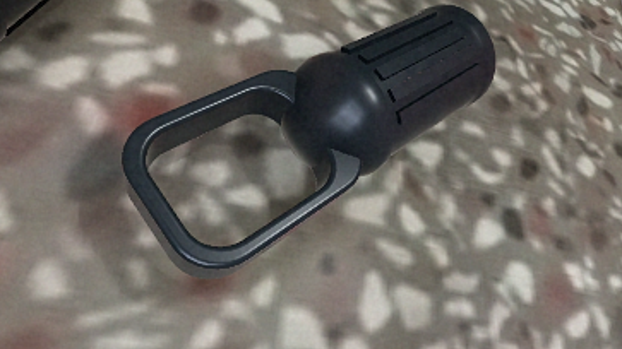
Along the camera's viewing axis, the black end cap at <389, 88> is 8.1 centimeters out.
Along the camera's viewing axis, the spot at pixel <155, 124> is 7.2 centimeters out.
The estimated depth of the spot at pixel <370, 57> from the camera is 8.1 centimeters.
The camera sees the spot at pixel <223, 264> at a depth of 6.7 centimeters.
The vector from the spot at pixel <155, 124> to the black end cap at <389, 88> has a length of 4.2 centimeters.
